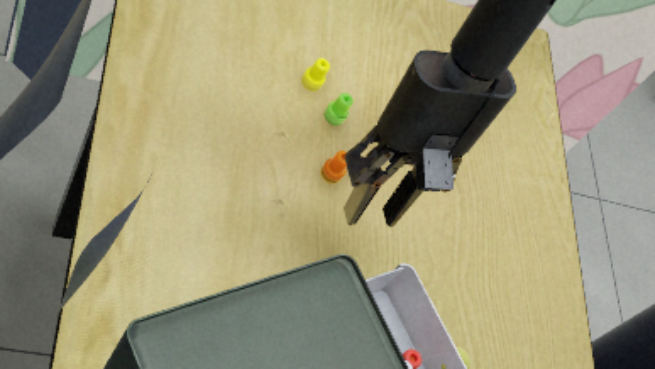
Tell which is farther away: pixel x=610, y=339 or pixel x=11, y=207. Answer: Pixel x=11, y=207.
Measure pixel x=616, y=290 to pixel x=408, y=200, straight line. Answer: Roughly 1.48 metres.
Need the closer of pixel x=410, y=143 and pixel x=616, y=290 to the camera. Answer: Pixel x=410, y=143.
